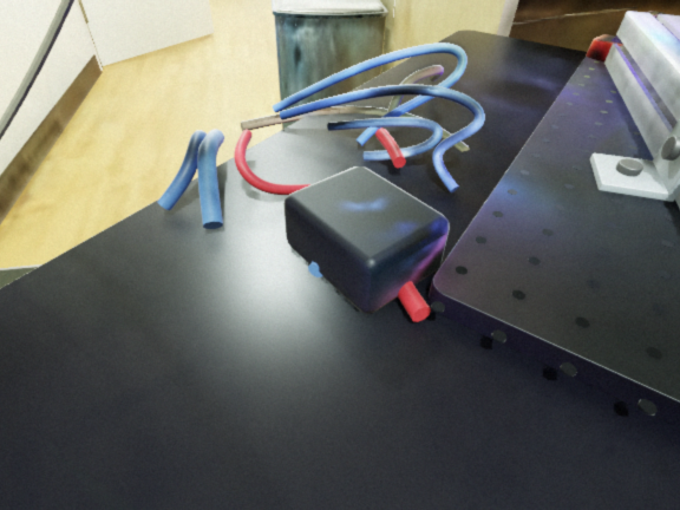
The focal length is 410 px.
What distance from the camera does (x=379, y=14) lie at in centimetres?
90.6

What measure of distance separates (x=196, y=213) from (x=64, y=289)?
0.07 meters

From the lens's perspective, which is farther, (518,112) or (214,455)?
(518,112)

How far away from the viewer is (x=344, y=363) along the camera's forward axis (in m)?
0.16

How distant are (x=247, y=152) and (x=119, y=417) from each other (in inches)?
7.21

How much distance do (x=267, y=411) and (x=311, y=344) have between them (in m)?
0.03

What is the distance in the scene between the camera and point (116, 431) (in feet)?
0.46

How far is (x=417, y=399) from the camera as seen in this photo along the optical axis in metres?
0.15

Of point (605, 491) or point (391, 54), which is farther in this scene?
point (391, 54)

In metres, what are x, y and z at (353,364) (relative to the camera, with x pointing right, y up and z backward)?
(0.005, -0.042, -0.159)

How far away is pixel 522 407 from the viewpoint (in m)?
0.15

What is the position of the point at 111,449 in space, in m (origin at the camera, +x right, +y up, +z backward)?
(-0.073, -0.063, -0.134)

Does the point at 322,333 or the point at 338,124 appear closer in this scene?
the point at 322,333

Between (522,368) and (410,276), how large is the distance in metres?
0.06

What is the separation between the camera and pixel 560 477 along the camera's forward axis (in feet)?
0.43

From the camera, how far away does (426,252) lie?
0.17 m

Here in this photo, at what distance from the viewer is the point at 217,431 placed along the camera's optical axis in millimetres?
139
